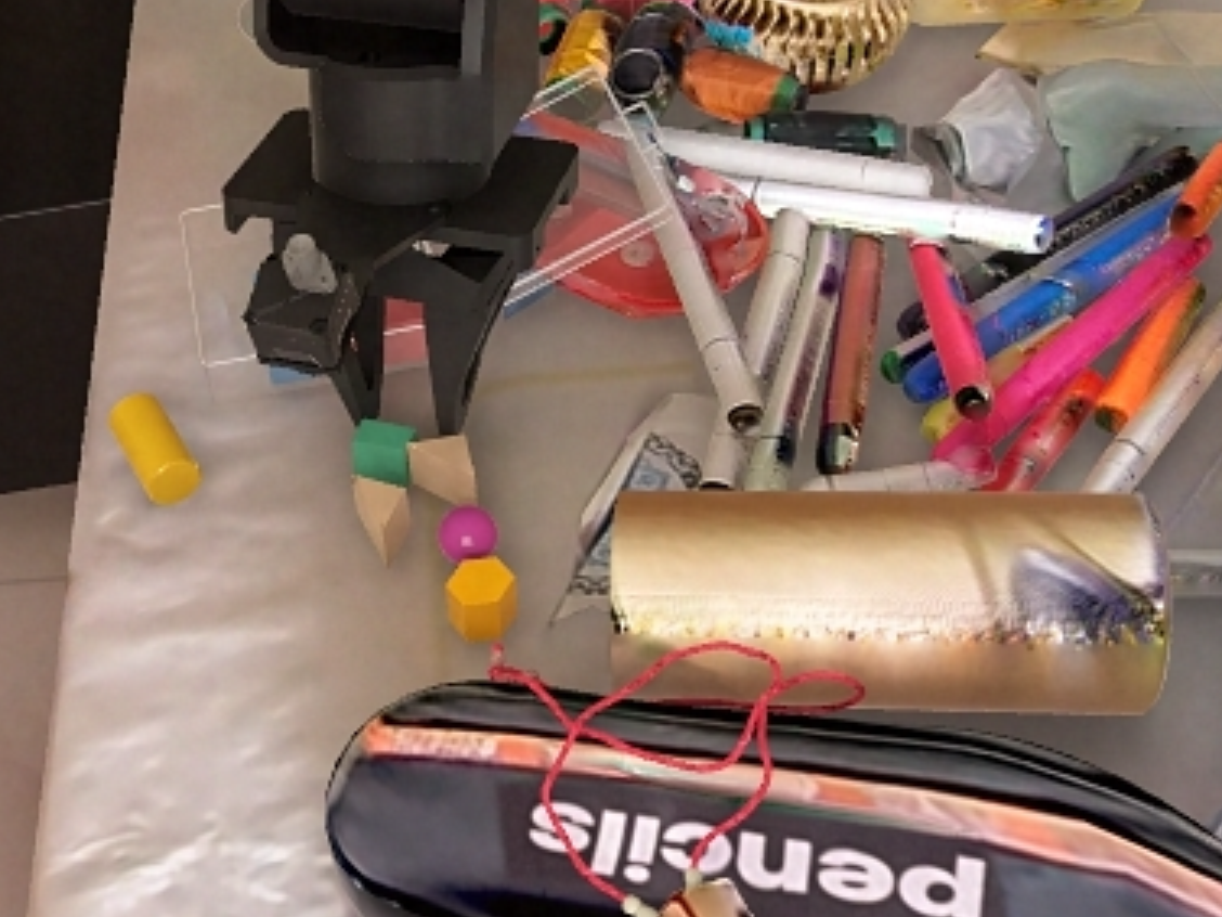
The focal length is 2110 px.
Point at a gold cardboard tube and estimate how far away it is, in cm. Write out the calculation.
Location: (992, 560)
Endpoints: (611, 603), (1172, 603)
Size in pixels = 1172 - 611 = 561 px
Real size ~ 15.7 cm
Depth = focal length * real size / size in pixels = 2110 * 15.7 / 561 = 59.0 cm
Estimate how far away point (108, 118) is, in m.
1.142
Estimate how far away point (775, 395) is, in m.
0.719
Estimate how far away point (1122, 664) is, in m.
0.597
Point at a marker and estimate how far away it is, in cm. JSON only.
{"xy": [1048, 375], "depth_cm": 70.9}
